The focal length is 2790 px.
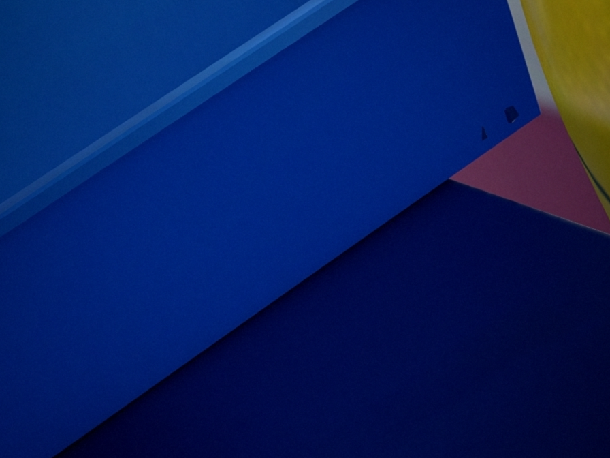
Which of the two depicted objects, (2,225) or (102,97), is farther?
(102,97)

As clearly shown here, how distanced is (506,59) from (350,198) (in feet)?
0.136

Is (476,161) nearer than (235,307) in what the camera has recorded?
No

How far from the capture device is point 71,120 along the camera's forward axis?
583 mm

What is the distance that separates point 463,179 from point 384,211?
0.443 ft

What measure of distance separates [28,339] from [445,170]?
0.298 ft

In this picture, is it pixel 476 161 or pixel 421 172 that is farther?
pixel 476 161

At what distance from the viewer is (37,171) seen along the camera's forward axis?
581 millimetres

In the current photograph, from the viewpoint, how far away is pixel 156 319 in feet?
1.658

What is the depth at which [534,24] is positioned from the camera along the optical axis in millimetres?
208

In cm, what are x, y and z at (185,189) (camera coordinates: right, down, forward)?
(-2.1, -0.7, 50.1)

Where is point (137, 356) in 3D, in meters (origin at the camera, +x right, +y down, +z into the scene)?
(-0.030, 0.023, 0.505)

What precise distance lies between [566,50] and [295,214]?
31.5 cm

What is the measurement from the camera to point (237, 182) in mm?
507

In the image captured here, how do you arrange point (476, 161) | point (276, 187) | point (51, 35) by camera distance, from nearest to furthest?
point (276, 187) → point (51, 35) → point (476, 161)

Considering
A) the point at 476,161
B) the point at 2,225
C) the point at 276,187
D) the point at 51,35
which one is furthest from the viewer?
the point at 476,161

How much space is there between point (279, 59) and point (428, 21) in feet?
0.107

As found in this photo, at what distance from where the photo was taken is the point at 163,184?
499 mm

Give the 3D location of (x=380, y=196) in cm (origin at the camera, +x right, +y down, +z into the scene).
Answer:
(1.4, -0.6, 52.6)

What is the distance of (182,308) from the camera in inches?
20.00

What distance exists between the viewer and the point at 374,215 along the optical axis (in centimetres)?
52.6

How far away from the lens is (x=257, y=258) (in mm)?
514

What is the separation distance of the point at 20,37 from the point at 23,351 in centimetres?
10.2
